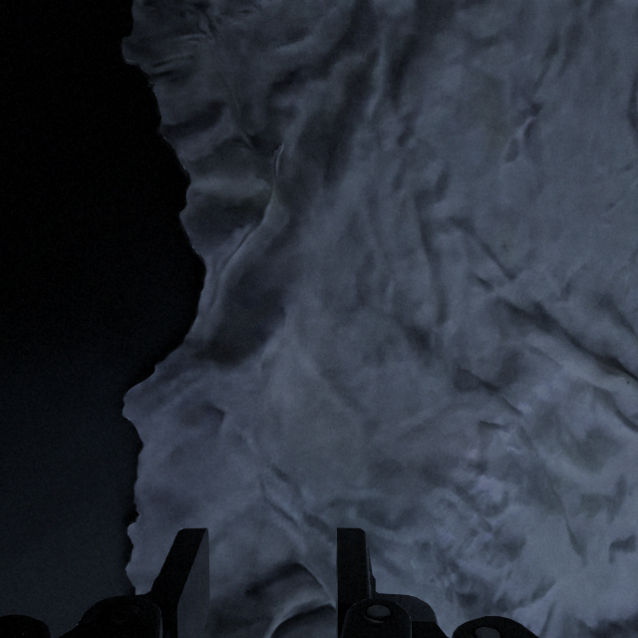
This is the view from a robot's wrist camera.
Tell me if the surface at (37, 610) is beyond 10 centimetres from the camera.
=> Yes
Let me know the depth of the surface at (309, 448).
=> 23.6 centimetres
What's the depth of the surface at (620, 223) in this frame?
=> 29.0 centimetres
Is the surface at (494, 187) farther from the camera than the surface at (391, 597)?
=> Yes
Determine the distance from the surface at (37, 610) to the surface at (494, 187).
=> 22.1 centimetres
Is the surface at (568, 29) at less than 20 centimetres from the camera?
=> No
